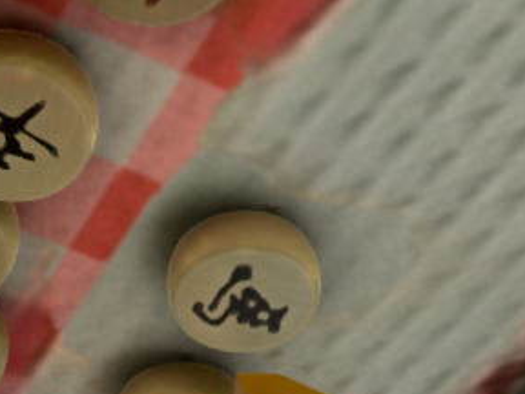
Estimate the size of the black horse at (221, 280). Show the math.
Physical size ≈ 2.6 cm
Edge pixels: (167, 280), (320, 280)
Size in the image = 320 − 167 = 153 px
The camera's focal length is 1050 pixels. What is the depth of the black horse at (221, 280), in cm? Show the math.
Distance from the camera = focal length × physical size ÷ size in the image = 1050 × 2.6 ÷ 153 = 17.8 cm
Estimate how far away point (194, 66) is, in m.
0.160
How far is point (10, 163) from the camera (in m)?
0.160
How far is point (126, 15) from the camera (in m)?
0.143
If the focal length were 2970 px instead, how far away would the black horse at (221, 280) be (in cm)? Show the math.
Distance from the camera = focal length × physical size ÷ size in the image = 2970 × 2.6 ÷ 153 = 50.5 cm
